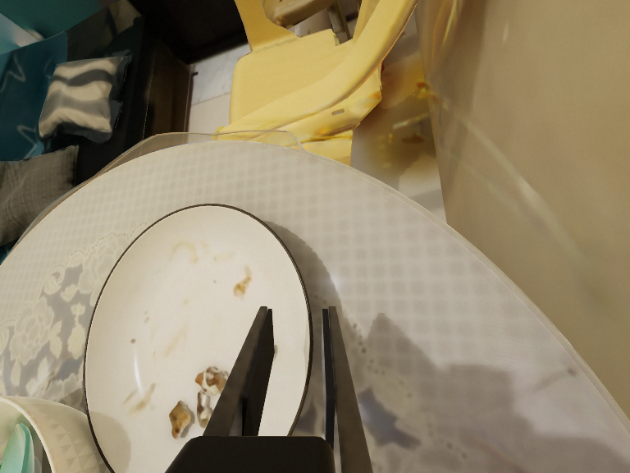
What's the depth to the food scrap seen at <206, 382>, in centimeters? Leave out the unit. 19.4
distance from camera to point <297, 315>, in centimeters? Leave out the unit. 18.1
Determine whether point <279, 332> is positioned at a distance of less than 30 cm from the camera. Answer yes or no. yes
